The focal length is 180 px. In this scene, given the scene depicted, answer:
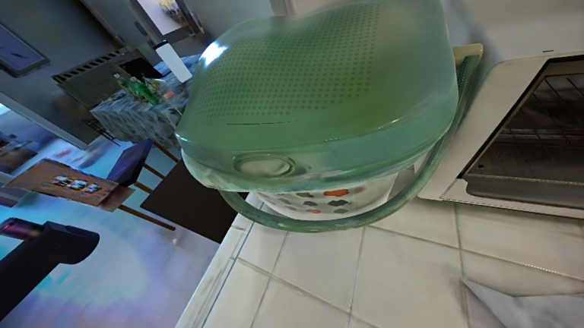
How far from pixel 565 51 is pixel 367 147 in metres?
0.124

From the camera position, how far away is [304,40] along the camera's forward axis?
142 millimetres

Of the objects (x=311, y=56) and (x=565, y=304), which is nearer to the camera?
(x=311, y=56)

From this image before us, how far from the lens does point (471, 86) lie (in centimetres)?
12.9

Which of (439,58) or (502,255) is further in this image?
(502,255)

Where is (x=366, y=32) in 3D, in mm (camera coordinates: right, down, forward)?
(54, -96, 128)

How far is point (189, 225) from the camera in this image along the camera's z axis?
0.626 m

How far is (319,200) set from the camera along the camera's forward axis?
189mm

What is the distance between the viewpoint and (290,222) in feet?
0.659

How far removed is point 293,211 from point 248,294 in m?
0.134

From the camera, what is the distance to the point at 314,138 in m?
0.102

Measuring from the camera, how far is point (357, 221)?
0.182 meters

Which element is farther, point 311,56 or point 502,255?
point 502,255

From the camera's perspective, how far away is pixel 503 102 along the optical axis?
123 mm

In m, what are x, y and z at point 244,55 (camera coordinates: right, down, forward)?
(-0.039, -0.090, 0.145)

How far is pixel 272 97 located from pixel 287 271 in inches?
9.35

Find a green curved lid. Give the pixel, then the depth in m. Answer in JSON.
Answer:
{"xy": [277, 90], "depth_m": 0.125}
